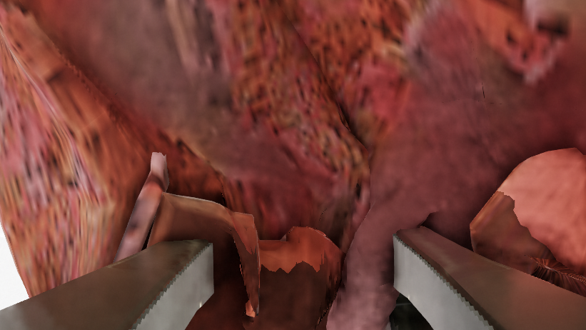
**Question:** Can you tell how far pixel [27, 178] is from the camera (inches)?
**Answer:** Somewhere near 3.8 in.

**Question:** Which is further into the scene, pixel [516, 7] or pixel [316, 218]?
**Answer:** Pixel [316, 218] is more distant.

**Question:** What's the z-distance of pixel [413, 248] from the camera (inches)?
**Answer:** Roughly 3.2 in from the viewpoint.

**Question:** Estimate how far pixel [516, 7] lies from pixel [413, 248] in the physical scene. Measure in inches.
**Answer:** ~1.4 in

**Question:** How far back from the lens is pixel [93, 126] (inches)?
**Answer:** The depth is 3.5 in.

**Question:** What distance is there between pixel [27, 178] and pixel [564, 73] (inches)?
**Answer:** About 3.3 in, straight-line.

